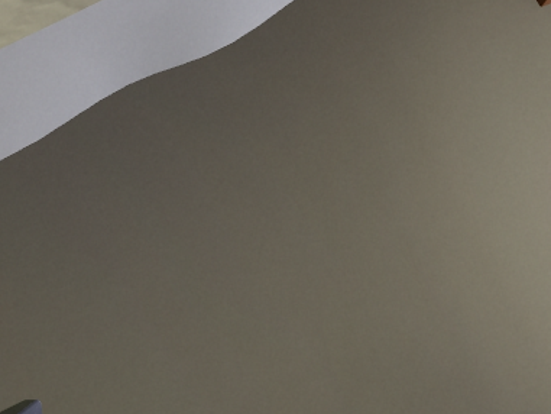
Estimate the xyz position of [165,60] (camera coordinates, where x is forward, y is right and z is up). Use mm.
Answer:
(455, -76, 101)

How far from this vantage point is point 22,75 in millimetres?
374

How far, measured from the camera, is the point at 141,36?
0.413 m

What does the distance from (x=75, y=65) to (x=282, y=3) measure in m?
0.163

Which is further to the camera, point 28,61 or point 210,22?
point 210,22

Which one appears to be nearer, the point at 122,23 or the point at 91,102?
the point at 122,23

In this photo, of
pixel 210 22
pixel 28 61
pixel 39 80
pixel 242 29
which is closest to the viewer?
pixel 28 61

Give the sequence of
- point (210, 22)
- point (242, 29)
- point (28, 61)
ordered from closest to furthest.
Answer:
point (28, 61) → point (210, 22) → point (242, 29)

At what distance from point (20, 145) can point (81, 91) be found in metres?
0.056

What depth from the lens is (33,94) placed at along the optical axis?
1.306 feet

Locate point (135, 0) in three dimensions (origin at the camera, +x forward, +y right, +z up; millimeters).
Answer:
(373, -79, 116)

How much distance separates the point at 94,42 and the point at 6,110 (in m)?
0.068

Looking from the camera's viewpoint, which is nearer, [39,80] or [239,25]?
[39,80]

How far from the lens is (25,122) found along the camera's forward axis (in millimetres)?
417

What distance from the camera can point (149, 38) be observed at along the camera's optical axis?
41.9cm

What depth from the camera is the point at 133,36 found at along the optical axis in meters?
0.408

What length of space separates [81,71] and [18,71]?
49mm

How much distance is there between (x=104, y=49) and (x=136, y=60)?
35 mm

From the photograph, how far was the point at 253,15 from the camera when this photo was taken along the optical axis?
464mm

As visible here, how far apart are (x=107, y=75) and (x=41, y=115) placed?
50mm

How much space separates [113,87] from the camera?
453 mm

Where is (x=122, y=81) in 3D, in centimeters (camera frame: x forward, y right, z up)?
(45.3, -10.6, 8.6)

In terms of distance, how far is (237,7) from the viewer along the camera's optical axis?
442 mm
